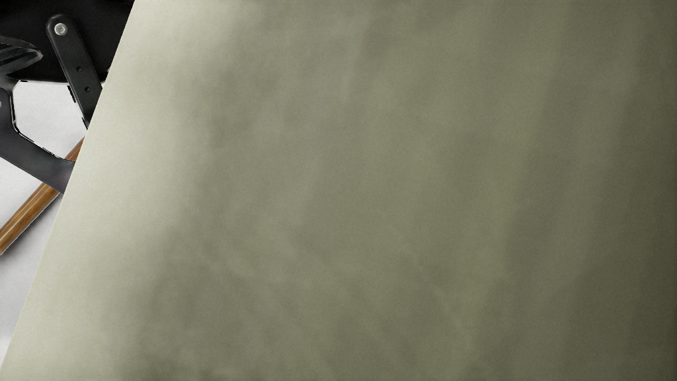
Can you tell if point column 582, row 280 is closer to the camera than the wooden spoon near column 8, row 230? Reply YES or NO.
YES
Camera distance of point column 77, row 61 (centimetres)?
Depth: 31.7 cm.
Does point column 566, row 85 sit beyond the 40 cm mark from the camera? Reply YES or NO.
NO
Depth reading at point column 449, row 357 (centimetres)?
Around 26.1 cm.
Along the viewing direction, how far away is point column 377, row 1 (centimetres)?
It's 28.5 cm away.
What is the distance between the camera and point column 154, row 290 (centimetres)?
The camera is 26.6 cm from point column 154, row 290.
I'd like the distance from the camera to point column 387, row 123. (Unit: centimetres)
Close to 27.6 cm.
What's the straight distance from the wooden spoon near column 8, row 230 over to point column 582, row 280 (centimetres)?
Roughly 40.2 cm.
